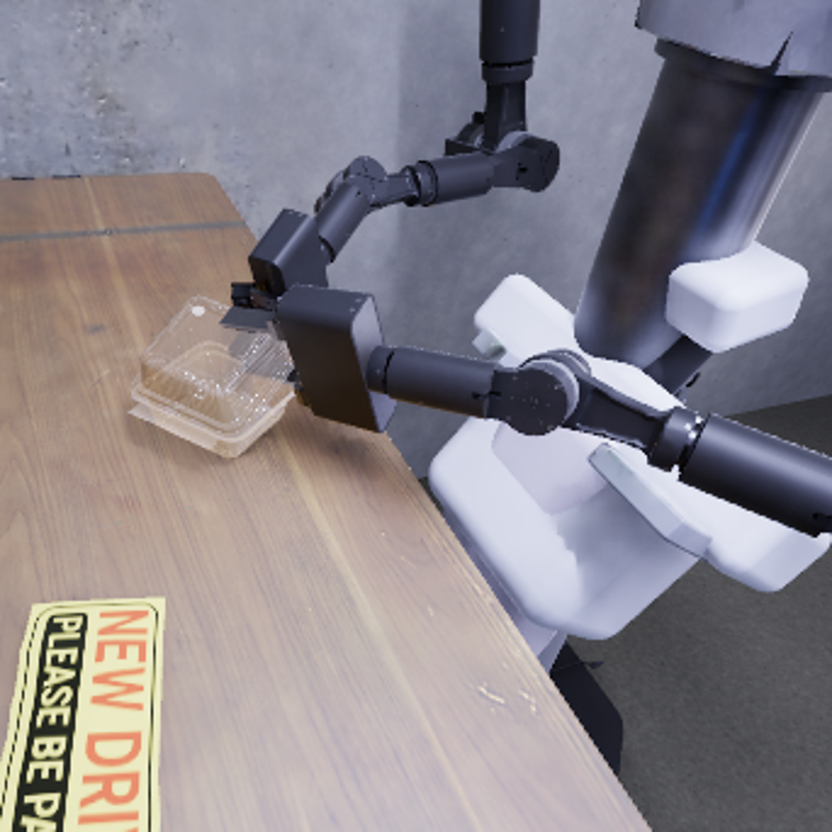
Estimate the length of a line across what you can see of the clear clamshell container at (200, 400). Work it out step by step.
Physical size ≈ 15.0 cm
Edge pixels: (148, 343), (282, 413)
Size in pixels = sqrt((282 - 148)^2 + (413 - 343)^2) = 151 px
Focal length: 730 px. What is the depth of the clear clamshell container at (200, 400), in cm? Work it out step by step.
Depth = focal length * physical size / size in pixels = 730 * 15.0 / 151 = 72.5 cm
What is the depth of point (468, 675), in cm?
56.5
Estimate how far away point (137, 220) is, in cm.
112.6
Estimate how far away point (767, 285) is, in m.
0.766
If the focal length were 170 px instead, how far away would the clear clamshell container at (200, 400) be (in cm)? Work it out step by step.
Depth = focal length * physical size / size in pixels = 170 * 15.0 / 151 = 16.9 cm
